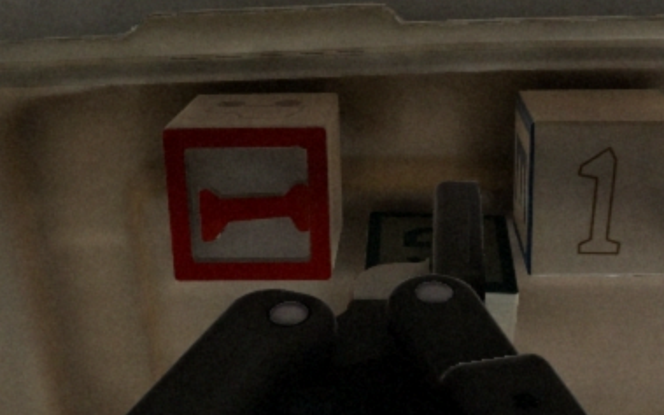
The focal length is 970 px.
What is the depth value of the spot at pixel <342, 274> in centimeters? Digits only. 22
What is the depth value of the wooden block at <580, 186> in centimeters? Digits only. 17
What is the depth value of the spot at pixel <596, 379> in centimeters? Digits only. 23
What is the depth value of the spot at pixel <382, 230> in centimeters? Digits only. 20
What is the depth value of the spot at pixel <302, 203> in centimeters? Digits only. 18
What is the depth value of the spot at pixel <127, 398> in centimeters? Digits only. 25
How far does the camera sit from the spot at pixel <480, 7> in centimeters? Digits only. 20
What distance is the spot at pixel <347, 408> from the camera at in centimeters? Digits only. 12
